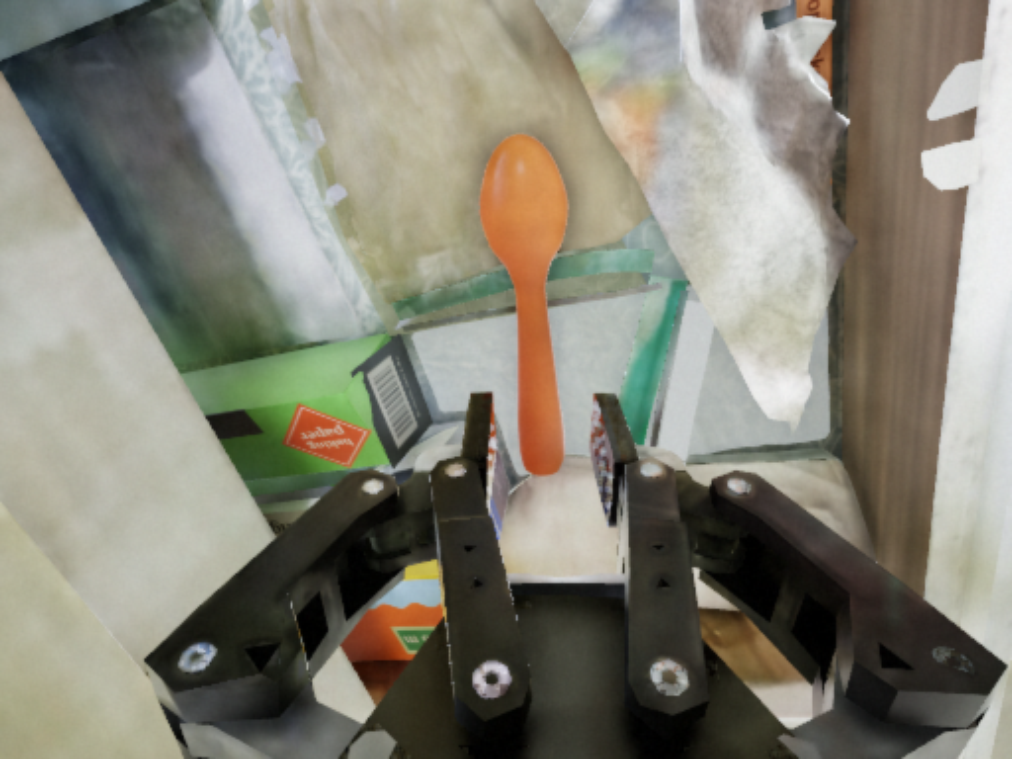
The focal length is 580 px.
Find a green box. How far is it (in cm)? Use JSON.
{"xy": [297, 416], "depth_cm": 23.0}
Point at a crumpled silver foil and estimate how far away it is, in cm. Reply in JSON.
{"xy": [779, 255], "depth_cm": 20.4}
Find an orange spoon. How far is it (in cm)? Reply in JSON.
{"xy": [530, 182], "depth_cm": 21.0}
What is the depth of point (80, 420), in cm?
15.1
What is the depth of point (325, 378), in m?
0.237
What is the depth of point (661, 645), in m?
0.090
